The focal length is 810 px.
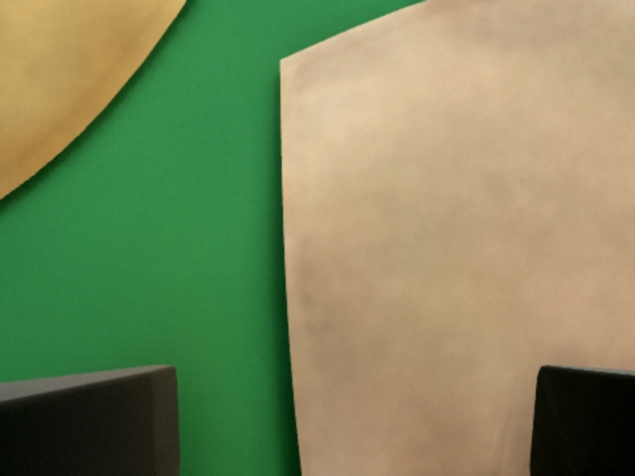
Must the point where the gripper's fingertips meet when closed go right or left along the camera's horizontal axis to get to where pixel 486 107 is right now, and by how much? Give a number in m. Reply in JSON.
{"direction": "right", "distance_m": 0.020}

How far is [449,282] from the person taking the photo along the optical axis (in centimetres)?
11.0

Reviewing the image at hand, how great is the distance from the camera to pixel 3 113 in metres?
0.119

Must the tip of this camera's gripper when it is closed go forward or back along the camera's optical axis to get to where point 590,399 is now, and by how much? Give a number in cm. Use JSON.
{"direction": "back", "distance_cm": 1.7}

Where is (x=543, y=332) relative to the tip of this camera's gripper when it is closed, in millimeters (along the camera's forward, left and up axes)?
(14, -25, 9)

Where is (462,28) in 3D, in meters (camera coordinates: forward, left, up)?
(0.126, -0.022, 0.032)

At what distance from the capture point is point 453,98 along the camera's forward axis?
0.120 meters

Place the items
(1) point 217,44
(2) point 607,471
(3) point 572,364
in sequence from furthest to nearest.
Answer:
(1) point 217,44 → (3) point 572,364 → (2) point 607,471

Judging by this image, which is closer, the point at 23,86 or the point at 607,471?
the point at 607,471

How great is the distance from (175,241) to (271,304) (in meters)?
0.017

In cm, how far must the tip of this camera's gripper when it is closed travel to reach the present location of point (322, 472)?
1.4

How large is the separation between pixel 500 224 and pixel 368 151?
0.070 feet

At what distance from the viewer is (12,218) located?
11.9 centimetres

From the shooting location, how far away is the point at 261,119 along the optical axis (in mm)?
125

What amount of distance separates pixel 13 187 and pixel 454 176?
0.064m

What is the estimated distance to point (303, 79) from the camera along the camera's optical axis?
123mm

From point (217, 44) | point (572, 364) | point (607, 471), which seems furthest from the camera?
point (217, 44)

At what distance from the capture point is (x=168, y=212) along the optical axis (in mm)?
120

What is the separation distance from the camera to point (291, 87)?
0.123 meters

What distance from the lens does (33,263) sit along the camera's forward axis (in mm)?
117

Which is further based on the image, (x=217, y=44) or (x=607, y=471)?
(x=217, y=44)

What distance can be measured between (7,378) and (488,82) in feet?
0.267

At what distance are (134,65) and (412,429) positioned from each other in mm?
68

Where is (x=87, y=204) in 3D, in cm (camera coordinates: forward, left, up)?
(12.0, 3.4, 0.5)

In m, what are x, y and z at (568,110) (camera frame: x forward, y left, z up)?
(0.119, -0.036, 0.019)

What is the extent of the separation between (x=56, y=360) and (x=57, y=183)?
0.027 metres

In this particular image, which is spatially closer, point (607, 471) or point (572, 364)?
point (607, 471)
